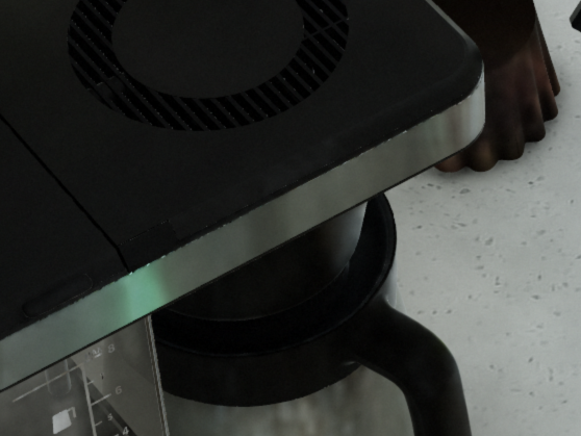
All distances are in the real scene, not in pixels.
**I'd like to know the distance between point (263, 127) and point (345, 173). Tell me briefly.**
Just about 0.04 meters.

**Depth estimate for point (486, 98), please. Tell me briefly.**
Approximately 1.79 meters.

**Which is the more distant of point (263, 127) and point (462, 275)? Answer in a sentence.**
Point (462, 275) is the farther one.

